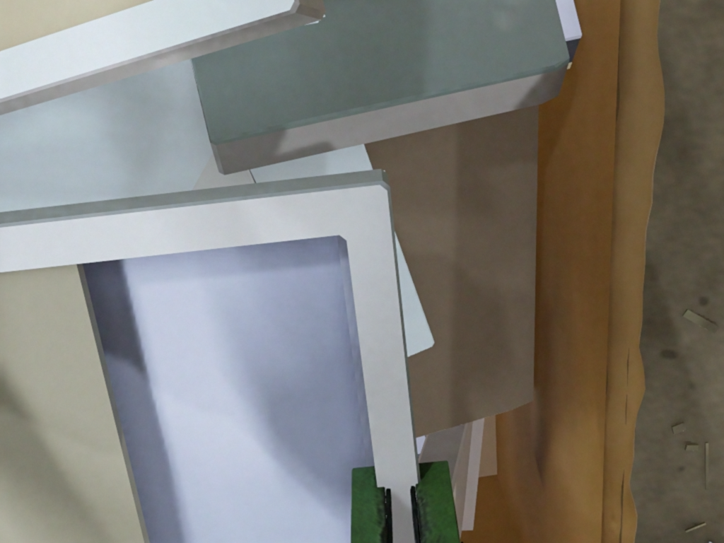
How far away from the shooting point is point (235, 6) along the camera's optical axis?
0.121 meters

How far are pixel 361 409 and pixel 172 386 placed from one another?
42 mm

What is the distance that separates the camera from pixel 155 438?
0.509ft

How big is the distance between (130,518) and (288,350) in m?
0.049

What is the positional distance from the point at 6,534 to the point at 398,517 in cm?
8.5

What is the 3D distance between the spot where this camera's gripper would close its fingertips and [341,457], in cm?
1.8

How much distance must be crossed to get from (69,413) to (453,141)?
0.132 meters

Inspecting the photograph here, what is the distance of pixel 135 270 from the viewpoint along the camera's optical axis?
0.144 metres

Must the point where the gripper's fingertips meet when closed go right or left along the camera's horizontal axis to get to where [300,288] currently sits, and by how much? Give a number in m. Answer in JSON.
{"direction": "left", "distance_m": 0.022}

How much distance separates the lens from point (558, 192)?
0.217 meters

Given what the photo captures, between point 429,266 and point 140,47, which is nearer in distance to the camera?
point 140,47

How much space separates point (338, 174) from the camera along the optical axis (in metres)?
0.138

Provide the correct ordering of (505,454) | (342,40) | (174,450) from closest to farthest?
(174,450) → (342,40) → (505,454)

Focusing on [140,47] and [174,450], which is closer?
[140,47]

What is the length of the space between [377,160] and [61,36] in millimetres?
97

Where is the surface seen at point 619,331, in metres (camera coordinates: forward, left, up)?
(0.181, -0.068, -0.016)

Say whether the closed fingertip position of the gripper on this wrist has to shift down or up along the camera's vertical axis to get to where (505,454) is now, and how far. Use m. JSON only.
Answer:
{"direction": "down", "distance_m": 0.041}

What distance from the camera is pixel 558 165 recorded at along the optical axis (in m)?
0.215

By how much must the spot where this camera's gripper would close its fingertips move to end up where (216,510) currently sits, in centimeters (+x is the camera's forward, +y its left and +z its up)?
(0.8, 4.3, -0.3)

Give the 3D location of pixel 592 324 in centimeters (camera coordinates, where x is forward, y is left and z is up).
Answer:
(19.3, -6.5, -1.5)

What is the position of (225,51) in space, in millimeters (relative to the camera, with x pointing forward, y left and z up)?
(177, 35, 57)

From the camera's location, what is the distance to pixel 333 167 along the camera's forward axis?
0.655 ft

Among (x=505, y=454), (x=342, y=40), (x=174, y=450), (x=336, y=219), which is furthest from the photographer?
(x=505, y=454)

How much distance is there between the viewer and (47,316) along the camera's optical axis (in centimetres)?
13.4

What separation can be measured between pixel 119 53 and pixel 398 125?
0.249ft

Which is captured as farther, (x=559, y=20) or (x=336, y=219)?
(x=559, y=20)

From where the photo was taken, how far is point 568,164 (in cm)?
20.5
